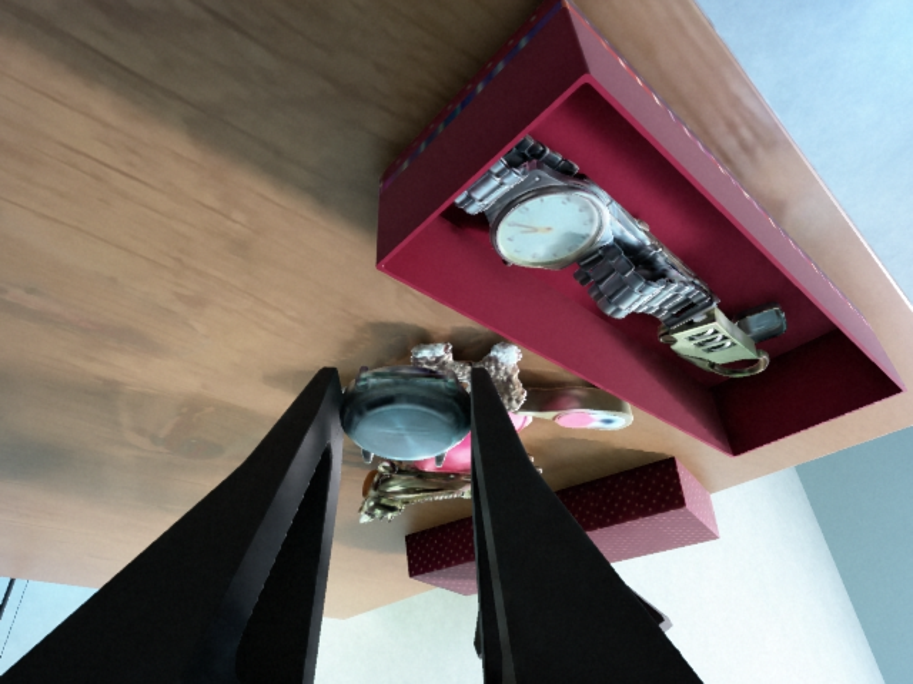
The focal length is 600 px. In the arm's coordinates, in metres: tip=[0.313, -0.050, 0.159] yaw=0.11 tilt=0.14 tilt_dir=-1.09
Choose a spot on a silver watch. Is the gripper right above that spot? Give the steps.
Silver watch: pixel (584, 215)
Spot straight below the gripper: (405, 188)
Offset right in the picture ~ 0.048 m
Offset up in the picture ~ -0.002 m
Picture right, in the arm's axes = (cos(yaw), sin(yaw)) = (cos(0.11), sin(0.11)) = (0.994, 0.110)
Picture up, in the arm's axes = (-sin(yaw), cos(yaw)) = (-0.110, 0.994)
Move = offset right * picture right + offset up * picture up = 0.048 * (0.994, 0.110) + (-0.002) * (-0.110, 0.994) = (0.048, 0.003) m
Goal = tip + move = (0.313, -0.050) + (0.048, 0.003) = (0.361, -0.047) m
Length of the move = sqrt(0.048**2 + 0.003**2) = 0.048 m
Lined up (within 0.02 m)? 0.048 >= 0.02, so no
